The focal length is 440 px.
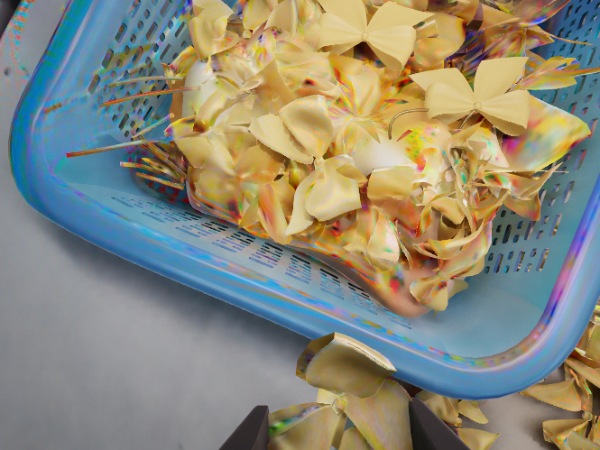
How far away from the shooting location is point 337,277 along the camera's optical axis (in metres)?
0.201

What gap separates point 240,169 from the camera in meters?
0.164

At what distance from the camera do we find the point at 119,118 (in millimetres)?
205

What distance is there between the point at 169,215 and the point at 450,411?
14.4 cm

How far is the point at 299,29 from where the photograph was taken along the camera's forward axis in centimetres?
17.4

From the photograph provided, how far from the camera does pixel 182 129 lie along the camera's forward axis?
164mm

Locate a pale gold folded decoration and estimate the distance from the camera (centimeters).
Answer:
(349, 382), 10.4 centimeters

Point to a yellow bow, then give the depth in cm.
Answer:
[340, 22], 16.9 cm

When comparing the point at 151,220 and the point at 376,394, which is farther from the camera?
the point at 151,220

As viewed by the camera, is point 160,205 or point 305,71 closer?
point 305,71

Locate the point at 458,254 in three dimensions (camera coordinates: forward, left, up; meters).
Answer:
(0.159, -0.057, -0.011)

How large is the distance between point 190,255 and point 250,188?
0.111 ft

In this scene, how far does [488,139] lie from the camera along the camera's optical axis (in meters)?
0.165

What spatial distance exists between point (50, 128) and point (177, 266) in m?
0.078

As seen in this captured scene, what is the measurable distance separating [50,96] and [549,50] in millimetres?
221

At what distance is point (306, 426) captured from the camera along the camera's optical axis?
3.95 inches

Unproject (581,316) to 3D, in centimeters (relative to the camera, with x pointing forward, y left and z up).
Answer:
(13.1, -8.4, -2.7)

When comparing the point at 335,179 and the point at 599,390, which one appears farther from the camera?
the point at 599,390

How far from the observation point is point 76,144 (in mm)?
184
